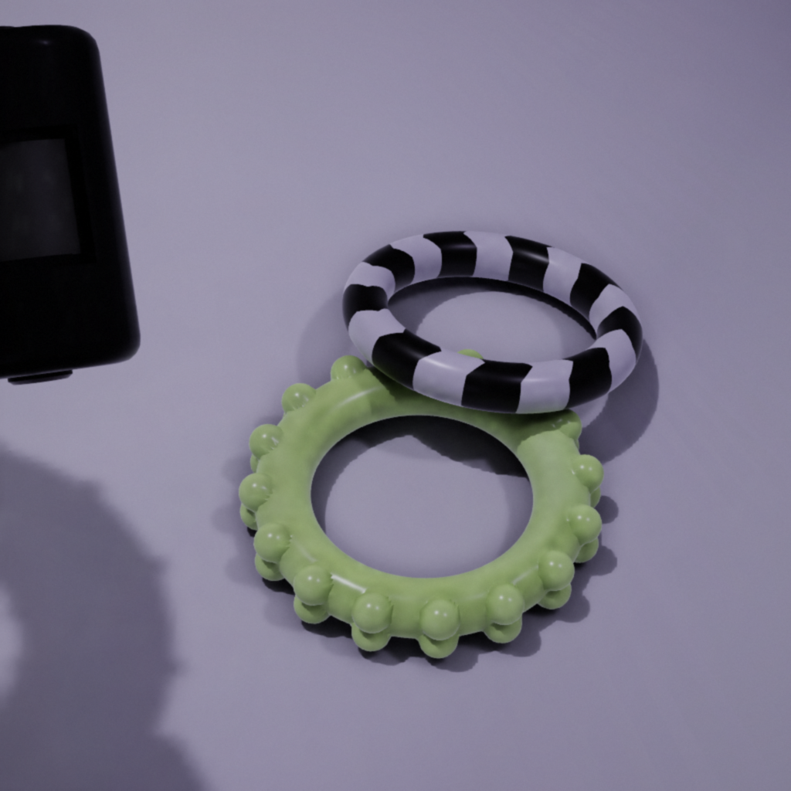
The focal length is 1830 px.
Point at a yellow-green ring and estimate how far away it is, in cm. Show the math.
Pixel: (449, 608)
Edge pixels: (248, 475), (590, 559)
Apparent span = √((590 − 248)² + (559 − 475)²) = 352 px
Physical span ≈ 6.4 cm
Depth = focal length × physical span / apparent span = 1830 × 6.4 / 352 = 33.3 cm
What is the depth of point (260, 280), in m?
0.39
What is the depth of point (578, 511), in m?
0.33
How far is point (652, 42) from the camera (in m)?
0.44
